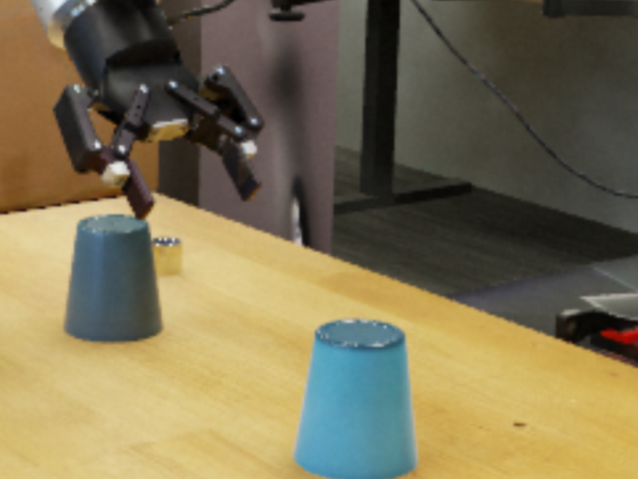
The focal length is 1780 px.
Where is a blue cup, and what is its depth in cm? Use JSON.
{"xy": [348, 361], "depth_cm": 106.5}
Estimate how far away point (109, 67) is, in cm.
125.7
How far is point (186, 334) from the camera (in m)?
1.353
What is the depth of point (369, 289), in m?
1.468
